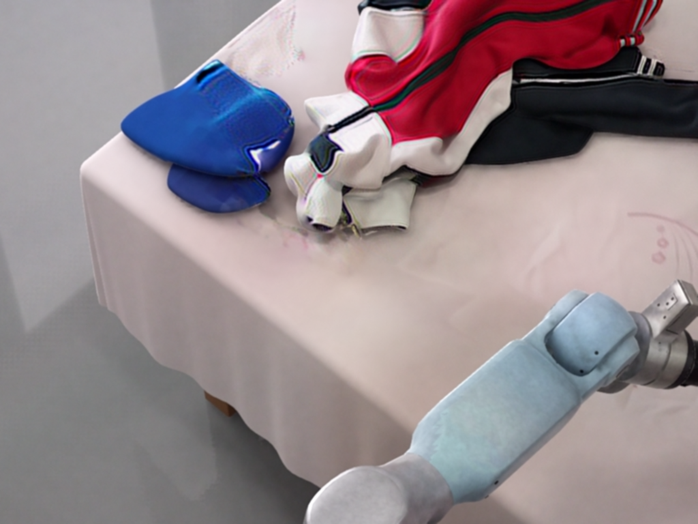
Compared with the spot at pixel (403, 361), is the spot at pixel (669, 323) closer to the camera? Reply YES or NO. YES
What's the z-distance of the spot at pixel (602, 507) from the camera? approx. 2.52 meters
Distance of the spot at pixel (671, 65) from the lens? approx. 2.93 meters
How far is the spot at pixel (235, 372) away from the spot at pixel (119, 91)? approx. 0.86 meters
